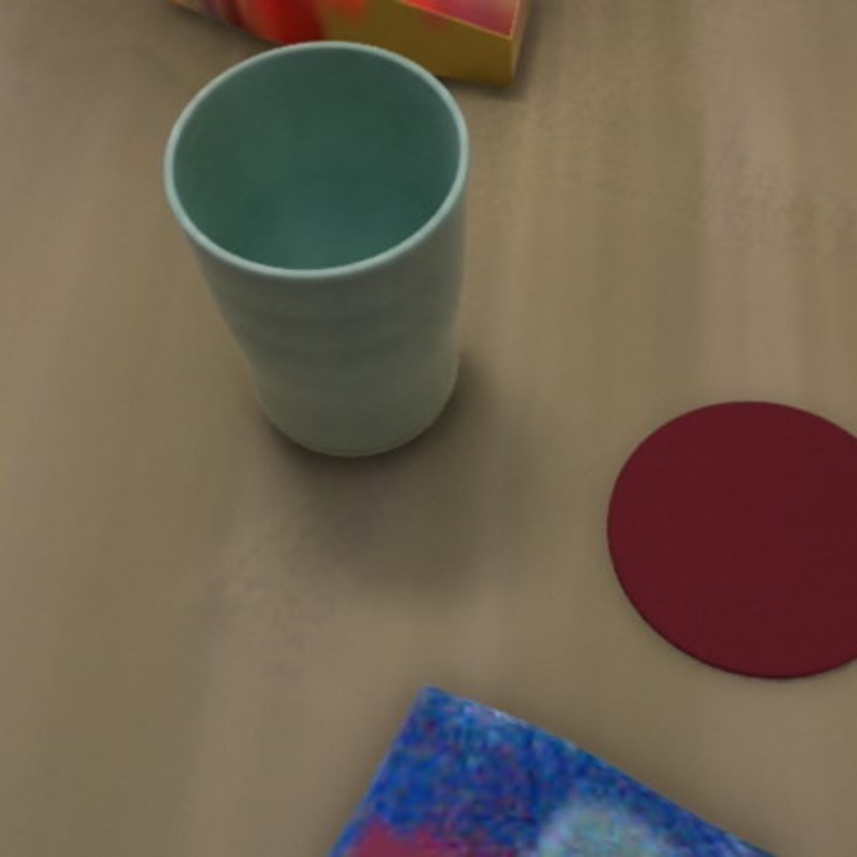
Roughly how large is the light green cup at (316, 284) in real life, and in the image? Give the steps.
Real span ~ 12.3 cm
Endpoints: (316, 41), (316, 451)
Span in the image = 451 - 41 = 410 px
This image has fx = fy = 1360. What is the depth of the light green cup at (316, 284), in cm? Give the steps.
Depth = focal length * real span / span in the image = 1360 * 12.3 / 410 = 40.8 cm
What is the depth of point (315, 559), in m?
0.41
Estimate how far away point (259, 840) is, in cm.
37.4
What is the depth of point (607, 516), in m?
0.41
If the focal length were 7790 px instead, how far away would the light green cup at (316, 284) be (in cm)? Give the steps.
Depth = focal length * real span / span in the image = 7790 * 12.3 / 410 = 233.7 cm
